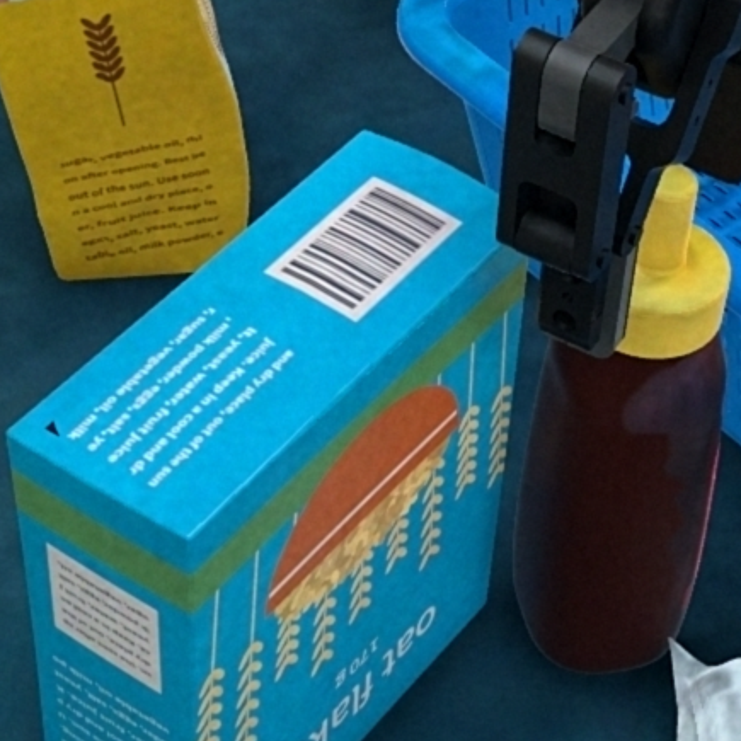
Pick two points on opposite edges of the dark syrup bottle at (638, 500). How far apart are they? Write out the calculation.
Physical size ≈ 5.8 cm
Edge pixels: (519, 483), (708, 510)
Size in pixels = sqrt((708 - 519)^2 + (510 - 483)^2) = 191 px
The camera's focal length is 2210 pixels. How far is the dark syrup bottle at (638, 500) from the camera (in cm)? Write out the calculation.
Depth = focal length * physical size / size in pixels = 2210 * 5.8 / 191 = 67.1 cm
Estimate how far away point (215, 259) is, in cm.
55.2
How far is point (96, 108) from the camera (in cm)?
72.1
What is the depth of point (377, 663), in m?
0.630
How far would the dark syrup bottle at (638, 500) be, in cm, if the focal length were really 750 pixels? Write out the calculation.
Depth = focal length * physical size / size in pixels = 750 * 5.8 / 191 = 22.8 cm
